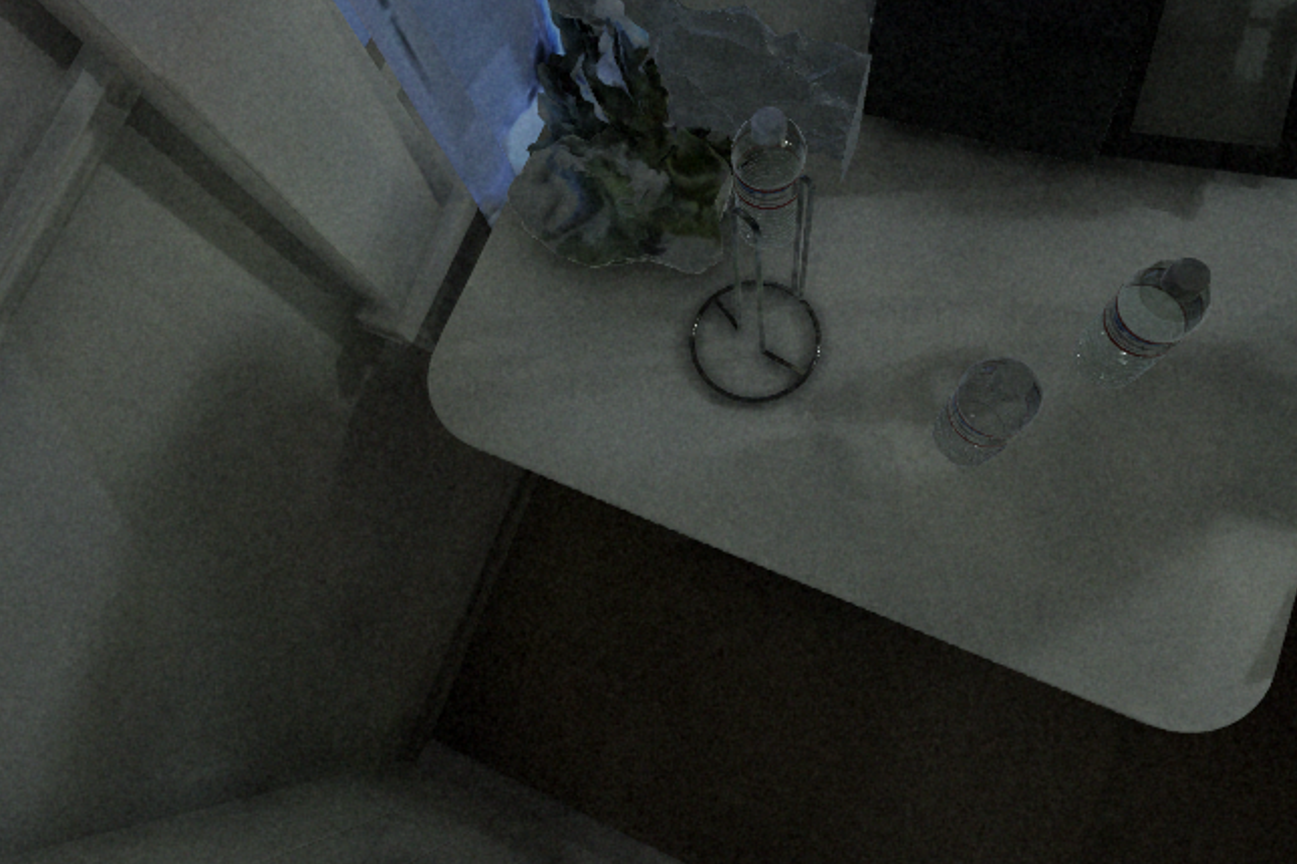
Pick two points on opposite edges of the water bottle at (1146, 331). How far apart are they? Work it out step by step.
Actual size ≈ 6.2 cm
Edge pixels: (1111, 296), (1167, 352)
Size in the image = sqrt((1167 - 1111)^2 + (352 - 296)^2) = 79 px
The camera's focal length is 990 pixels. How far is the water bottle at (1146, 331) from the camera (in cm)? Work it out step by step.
Depth = focal length * actual size / size in the image = 990 * 6.2 / 79 = 77.7 cm
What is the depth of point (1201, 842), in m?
1.436
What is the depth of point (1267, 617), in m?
0.830
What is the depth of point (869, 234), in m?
0.971
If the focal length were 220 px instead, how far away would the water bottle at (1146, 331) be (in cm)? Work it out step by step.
Depth = focal length * actual size / size in the image = 220 * 6.2 / 79 = 17.3 cm
